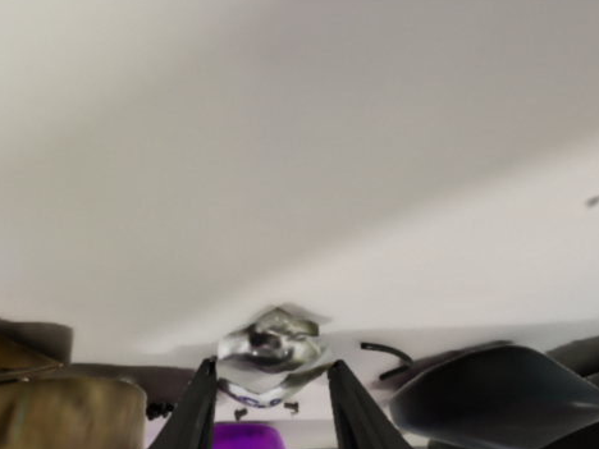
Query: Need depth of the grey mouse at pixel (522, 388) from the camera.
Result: ~11.6 cm
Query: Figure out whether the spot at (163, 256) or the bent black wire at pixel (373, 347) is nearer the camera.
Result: the spot at (163, 256)
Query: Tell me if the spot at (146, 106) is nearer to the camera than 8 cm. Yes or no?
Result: yes
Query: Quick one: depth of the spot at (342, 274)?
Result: ~7.4 cm
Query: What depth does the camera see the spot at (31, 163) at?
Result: ~3.4 cm
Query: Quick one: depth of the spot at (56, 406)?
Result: ~7.2 cm
